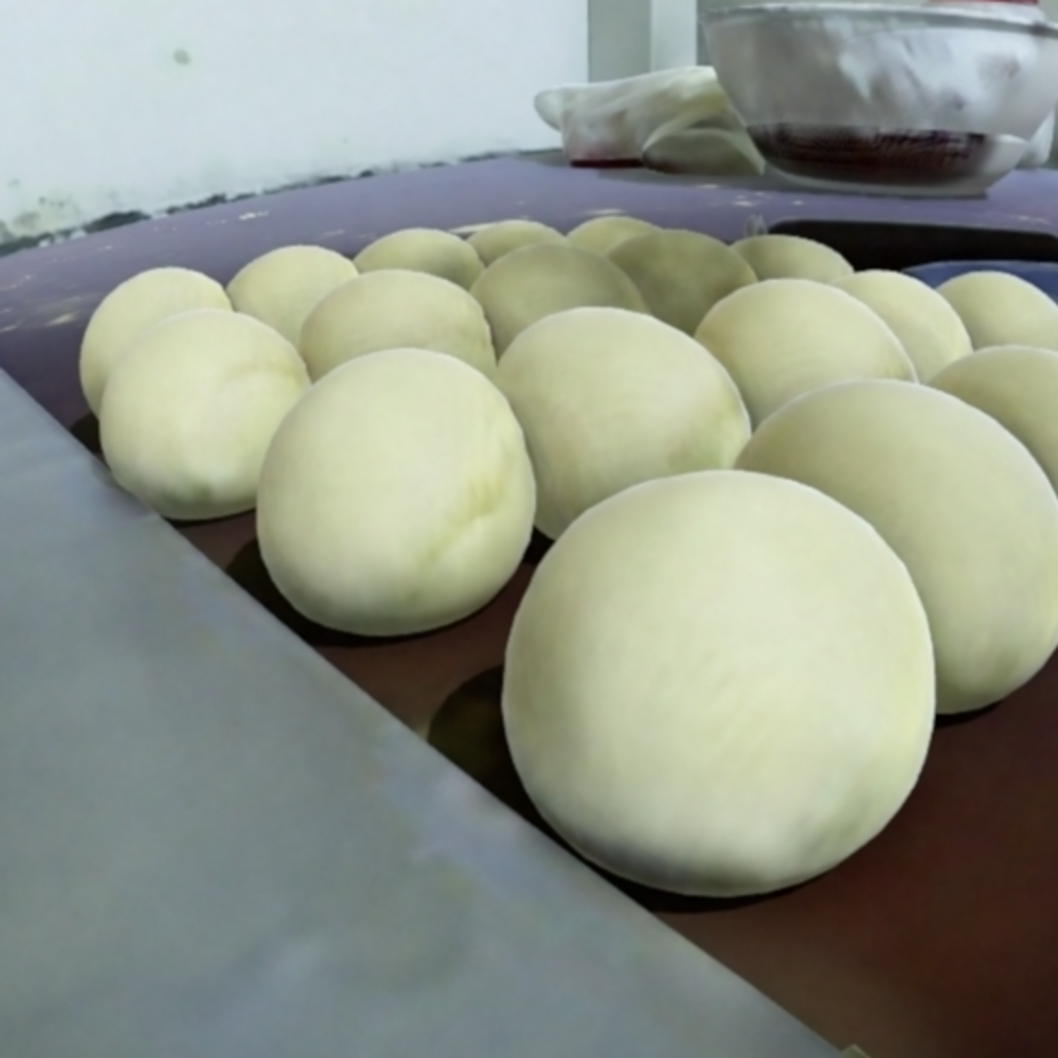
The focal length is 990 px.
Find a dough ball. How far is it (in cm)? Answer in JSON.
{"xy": [375, 510], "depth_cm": 9.3}
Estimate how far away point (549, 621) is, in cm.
6.7
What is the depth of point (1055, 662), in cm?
9.5
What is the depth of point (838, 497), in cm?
8.3
